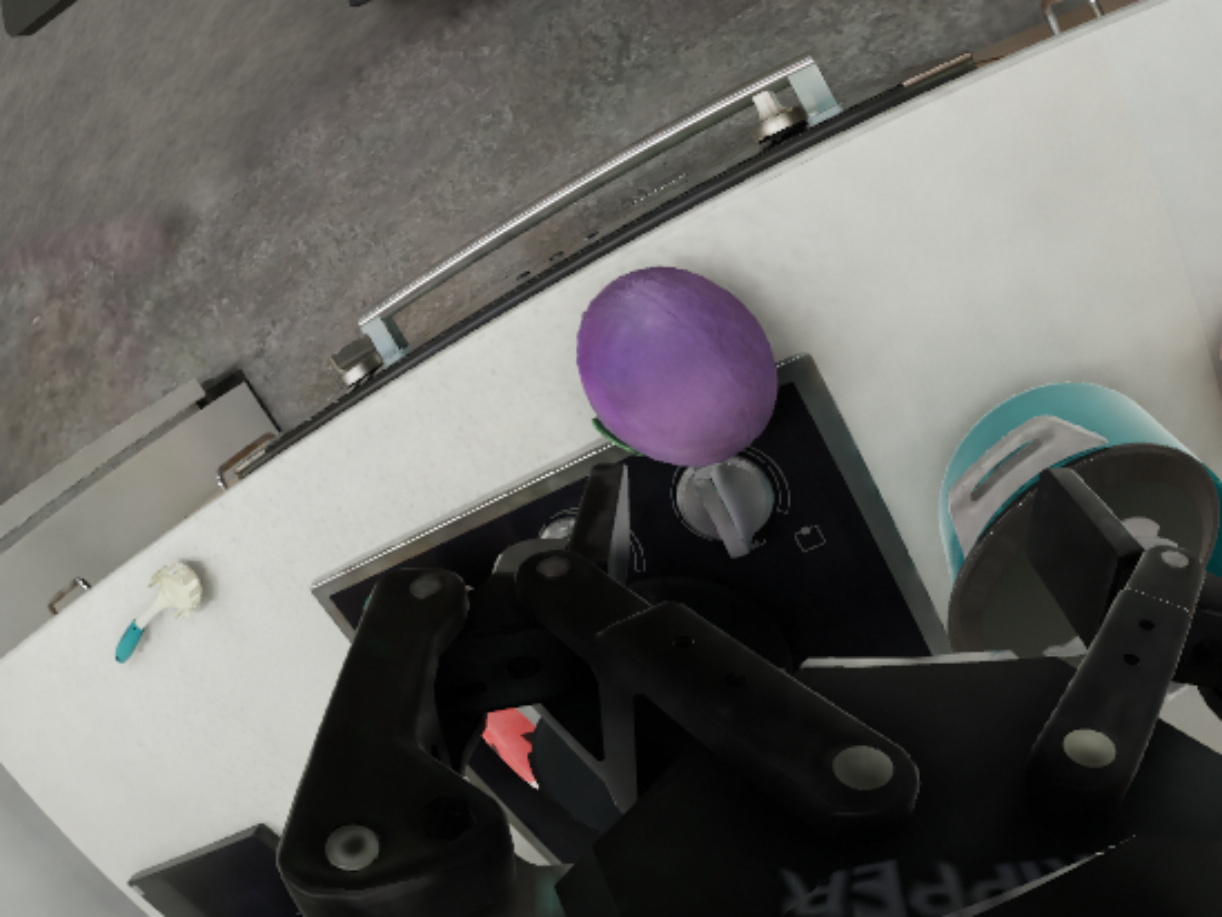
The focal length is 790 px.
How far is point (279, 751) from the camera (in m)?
0.474
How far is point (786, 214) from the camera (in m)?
0.302
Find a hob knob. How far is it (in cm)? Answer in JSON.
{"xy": [726, 486], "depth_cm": 33.5}
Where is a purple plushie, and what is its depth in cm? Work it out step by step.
Location: (668, 332)
Edges: (577, 366), (774, 366)
Size in the image = 774 - 577 = 197 px
Physical size ≈ 7.1 cm
Depth = focal length · physical size / size in the image = 790 · 7.1 / 197 = 28.5 cm
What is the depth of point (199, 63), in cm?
113.4
